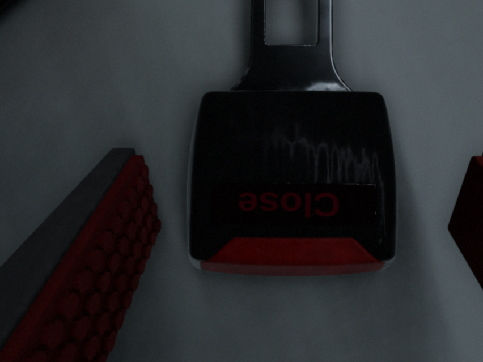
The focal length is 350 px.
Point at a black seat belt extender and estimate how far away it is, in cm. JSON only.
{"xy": [288, 204], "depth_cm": 7.6}
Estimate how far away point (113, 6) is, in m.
0.105
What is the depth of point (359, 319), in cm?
10.6
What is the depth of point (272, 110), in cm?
8.0
